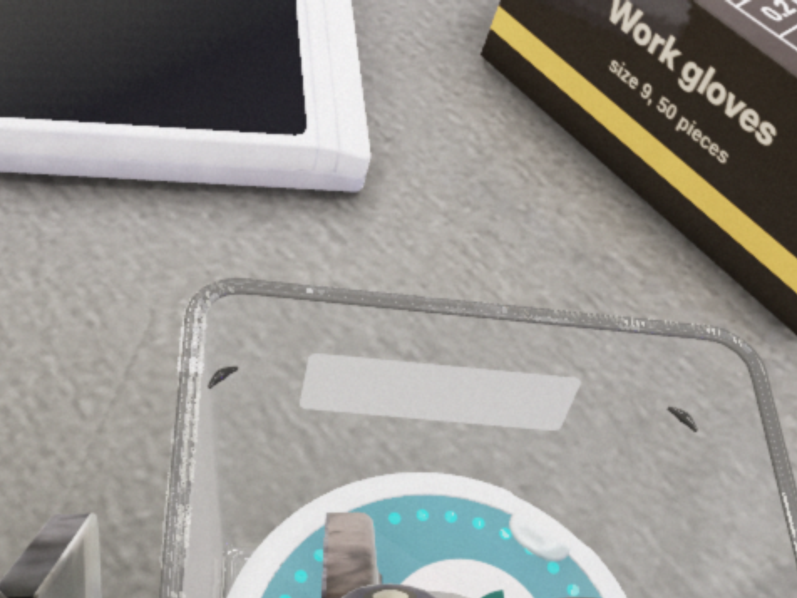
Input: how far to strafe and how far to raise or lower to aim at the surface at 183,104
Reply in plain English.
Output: You'd go 20mm left and 77mm up.
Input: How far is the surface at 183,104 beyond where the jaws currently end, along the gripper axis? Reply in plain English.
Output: I'd say 151mm.
